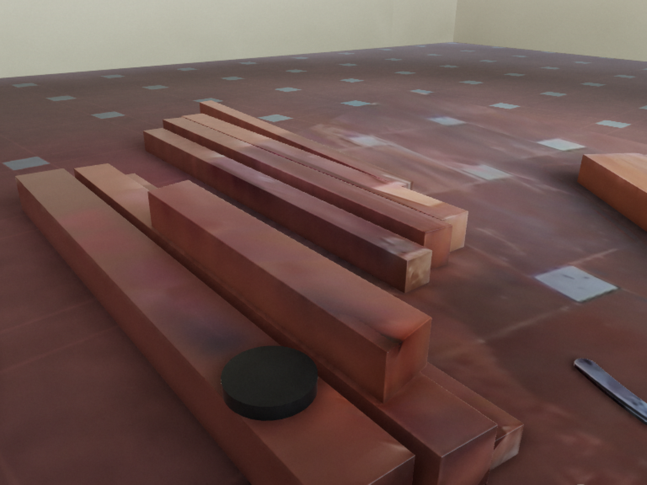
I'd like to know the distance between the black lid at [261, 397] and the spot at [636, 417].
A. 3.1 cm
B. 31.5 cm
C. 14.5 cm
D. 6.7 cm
B
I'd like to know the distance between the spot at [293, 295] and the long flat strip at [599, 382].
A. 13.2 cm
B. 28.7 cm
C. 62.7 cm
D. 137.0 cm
B
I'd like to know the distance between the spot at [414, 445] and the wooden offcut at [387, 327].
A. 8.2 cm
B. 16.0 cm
A
